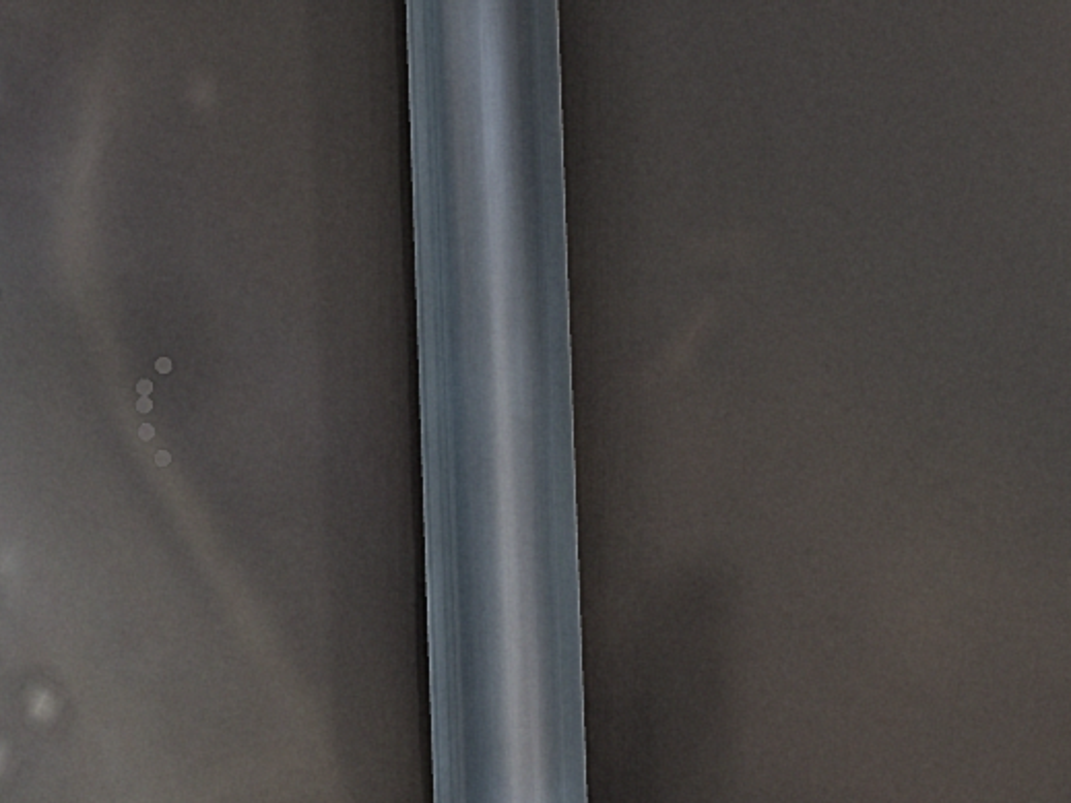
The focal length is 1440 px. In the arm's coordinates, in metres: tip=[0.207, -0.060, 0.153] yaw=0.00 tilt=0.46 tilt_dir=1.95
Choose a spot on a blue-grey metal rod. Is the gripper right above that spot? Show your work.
Blue-grey metal rod: at (502, 451)
Where the gripper would land: (504, 641)
Offset right in the picture ≈ 0.000 m
Offset up in the picture ≈ 0.017 m
Picture right, in the arm's axes = (cos(yaw), sin(yaw)) = (cos(0.00), sin(0.00)) = (1.000, 0.000)
Picture up, in the arm's axes = (-sin(yaw), cos(yaw)) = (0.000, 1.000)
Move = offset right · picture right + offset up · picture up = 0.000 · (1.000, 0.000) + 0.017 · (0.000, 1.000) = (0.000, 0.017) m
New position = tip + move = (0.207, -0.060) + (0.000, 0.017) = (0.207, -0.043) m
Length of the move = √(0.000² + 0.017²) = 0.017 m
Lined up (within 0.02 m)? 0.017 < 0.02, so yes
